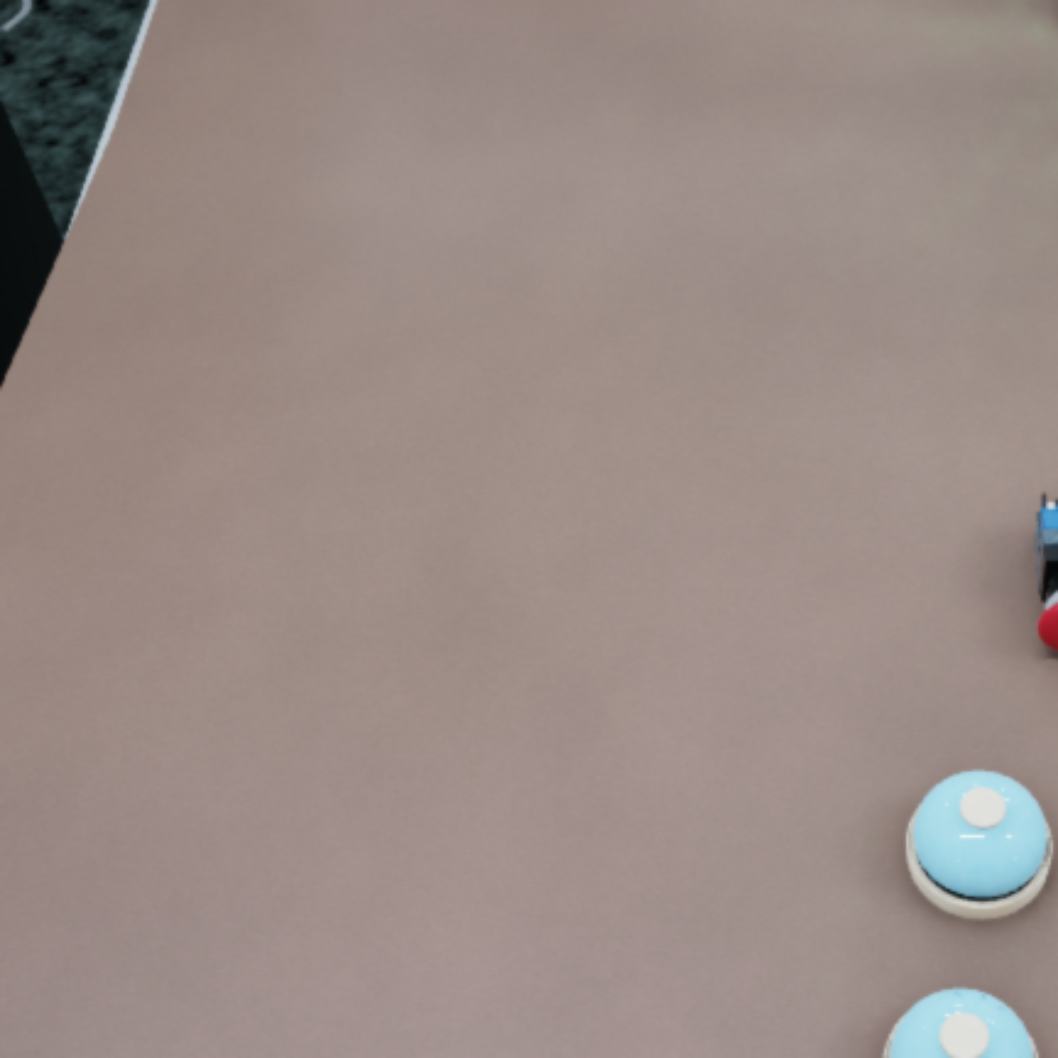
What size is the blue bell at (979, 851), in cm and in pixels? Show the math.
Physical size ~ 6.4 cm
Opposite edges: (979, 772), (979, 918)
Size in pixels = 918 - 772 = 146 px
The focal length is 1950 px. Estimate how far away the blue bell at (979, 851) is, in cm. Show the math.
Depth = focal length * physical size / size in pixels = 1950 * 6.4 / 146 = 85.5 cm
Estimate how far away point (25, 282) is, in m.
1.721
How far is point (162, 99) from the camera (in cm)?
122.6
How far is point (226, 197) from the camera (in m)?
1.169
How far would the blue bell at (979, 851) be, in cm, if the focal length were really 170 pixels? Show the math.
Depth = focal length * physical size / size in pixels = 170 * 6.4 / 146 = 7.5 cm
